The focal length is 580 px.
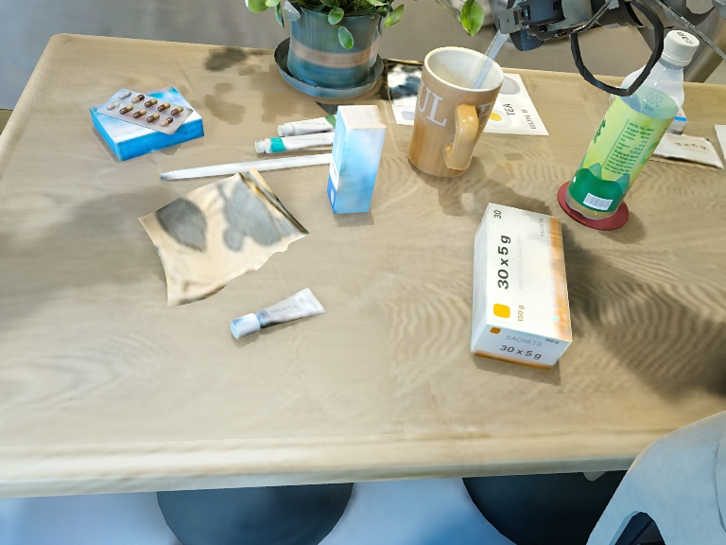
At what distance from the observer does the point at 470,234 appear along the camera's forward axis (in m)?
0.655

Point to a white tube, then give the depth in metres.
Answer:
(295, 141), 0.701 metres

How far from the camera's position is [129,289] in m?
0.543

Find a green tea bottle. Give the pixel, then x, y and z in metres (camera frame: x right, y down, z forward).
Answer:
[630, 122], at (0.274, -0.154, 0.593)

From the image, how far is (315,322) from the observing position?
54.7 centimetres

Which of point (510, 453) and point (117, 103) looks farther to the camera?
point (117, 103)

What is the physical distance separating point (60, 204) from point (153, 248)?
0.116 meters

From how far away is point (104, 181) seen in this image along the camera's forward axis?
0.631m

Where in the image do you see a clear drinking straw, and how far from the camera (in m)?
(500, 37), 0.590 m

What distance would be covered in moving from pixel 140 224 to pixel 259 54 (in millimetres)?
372

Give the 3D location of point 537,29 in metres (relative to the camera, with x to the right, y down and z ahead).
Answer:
(0.159, -0.221, 0.526)

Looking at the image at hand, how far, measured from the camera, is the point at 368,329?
21.63 inches

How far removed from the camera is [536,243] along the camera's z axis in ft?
1.910

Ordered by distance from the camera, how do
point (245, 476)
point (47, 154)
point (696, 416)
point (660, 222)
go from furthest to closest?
1. point (660, 222)
2. point (47, 154)
3. point (696, 416)
4. point (245, 476)

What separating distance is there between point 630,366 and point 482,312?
0.539ft

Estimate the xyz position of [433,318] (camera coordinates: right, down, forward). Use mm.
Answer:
(69, 45, 569)

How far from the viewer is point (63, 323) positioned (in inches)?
20.07

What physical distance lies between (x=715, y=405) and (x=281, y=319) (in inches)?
16.44

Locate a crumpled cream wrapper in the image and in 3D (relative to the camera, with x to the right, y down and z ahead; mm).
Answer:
(190, 248), at (-167, -23, 557)

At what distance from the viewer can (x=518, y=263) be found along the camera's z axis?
0.560m

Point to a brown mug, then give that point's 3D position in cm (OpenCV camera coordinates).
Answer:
(444, 152), at (9.3, -13.6, 65.6)

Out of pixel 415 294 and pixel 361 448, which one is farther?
pixel 415 294
